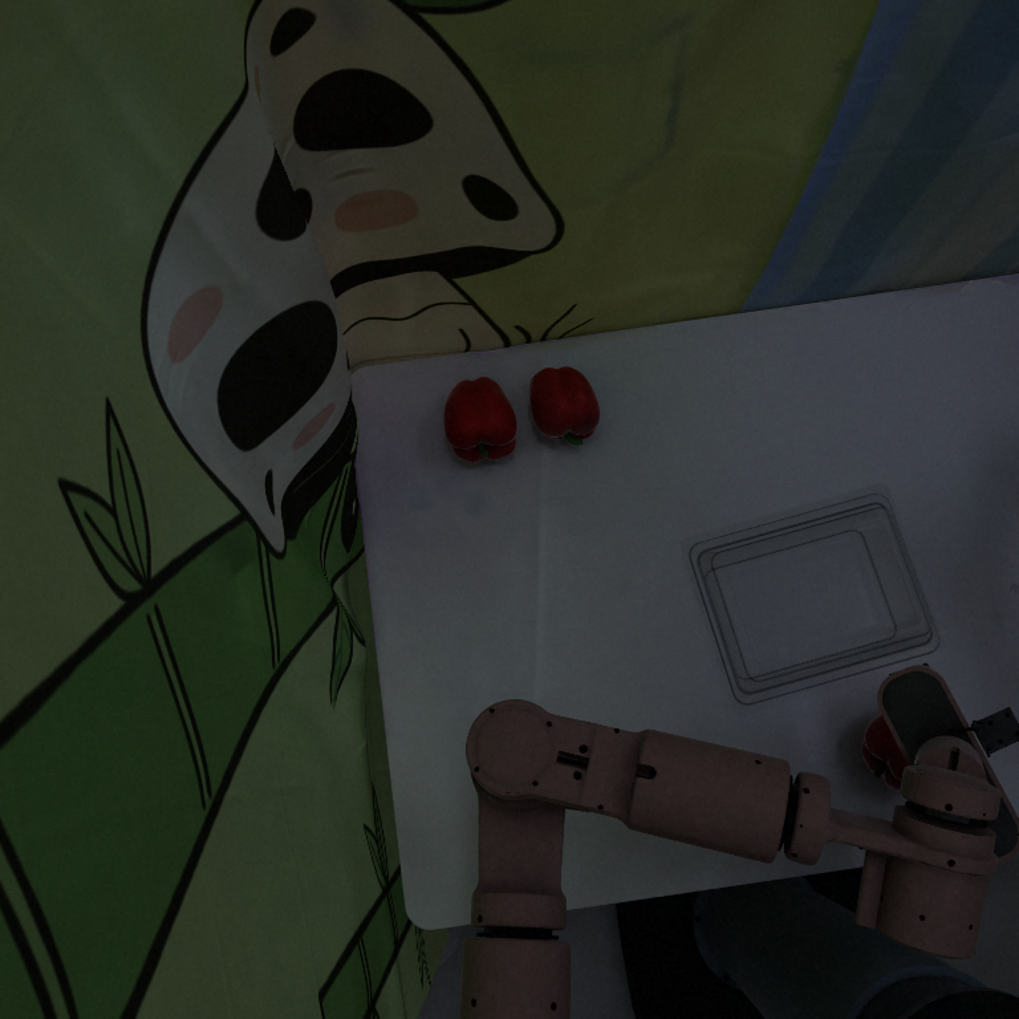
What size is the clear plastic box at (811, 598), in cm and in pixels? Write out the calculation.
Real size ≈ 22.5 cm
Edges: (706, 629), (919, 568)
Size in pixels = sqrt((919 - 706)^2 + (629 - 568)^2) = 222 px
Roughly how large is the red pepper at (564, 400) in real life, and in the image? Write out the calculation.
Real size ≈ 7.5 cm
Edges: (564, 366), (564, 436)
Size in pixels = 436 - 366 = 70 px
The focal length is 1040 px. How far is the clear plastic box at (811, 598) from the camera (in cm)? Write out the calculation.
Distance = focal length * real size / size in pixels = 1040 * 22.5 / 222 = 105.4 cm
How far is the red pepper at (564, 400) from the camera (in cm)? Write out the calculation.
Distance = focal length * real size / size in pixels = 1040 * 7.5 / 70 = 111.4 cm
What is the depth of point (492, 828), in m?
0.735
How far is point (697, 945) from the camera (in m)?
1.679
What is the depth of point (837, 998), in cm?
99.3
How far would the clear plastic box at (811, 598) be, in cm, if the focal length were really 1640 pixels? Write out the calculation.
Distance = focal length * real size / size in pixels = 1640 * 22.5 / 222 = 166.2 cm
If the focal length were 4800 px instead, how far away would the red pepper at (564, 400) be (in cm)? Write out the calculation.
Distance = focal length * real size / size in pixels = 4800 * 7.5 / 70 = 514.3 cm
